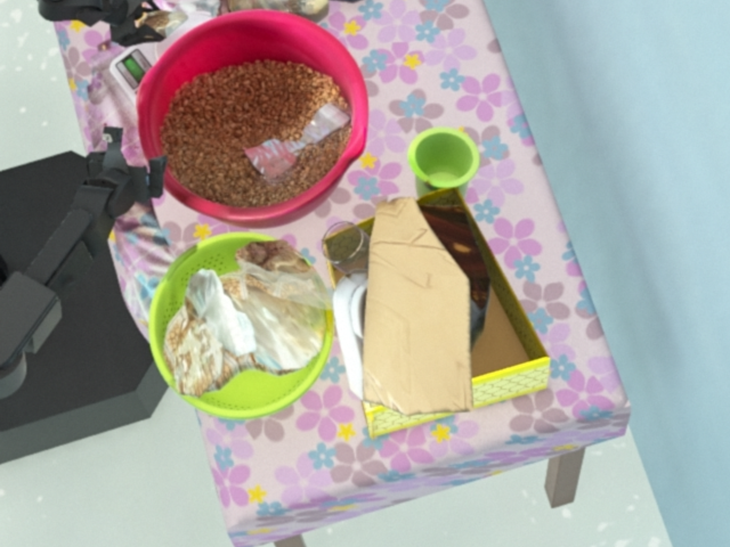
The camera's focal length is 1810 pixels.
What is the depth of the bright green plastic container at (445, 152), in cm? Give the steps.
True size ~ 12.7 cm
Opposite edges: (408, 161), (478, 164)
Size in the image = sqrt((478 - 408)**2 + (164 - 161)**2) = 70 px
Depth = focal length * true size / size in the image = 1810 * 12.7 / 70 = 328.4 cm
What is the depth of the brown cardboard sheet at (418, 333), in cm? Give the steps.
True size ~ 36.7 cm
Opposite edges: (418, 206), (418, 414)
Size in the image = 414 - 206 = 208 px
Depth = focal length * true size / size in the image = 1810 * 36.7 / 208 = 319.4 cm
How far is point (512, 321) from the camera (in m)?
3.29
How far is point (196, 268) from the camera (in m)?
3.31
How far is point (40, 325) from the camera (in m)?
2.82
